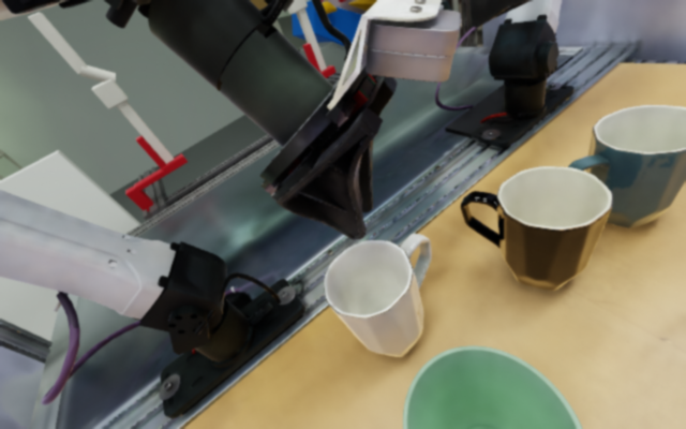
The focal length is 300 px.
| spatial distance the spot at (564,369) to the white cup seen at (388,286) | 17 cm |
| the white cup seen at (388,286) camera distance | 35 cm |
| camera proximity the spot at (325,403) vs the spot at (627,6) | the spot at (325,403) |
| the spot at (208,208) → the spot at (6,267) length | 48 cm |
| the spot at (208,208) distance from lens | 71 cm |
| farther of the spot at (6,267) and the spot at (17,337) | the spot at (17,337) |
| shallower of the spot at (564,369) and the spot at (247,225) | the spot at (564,369) |
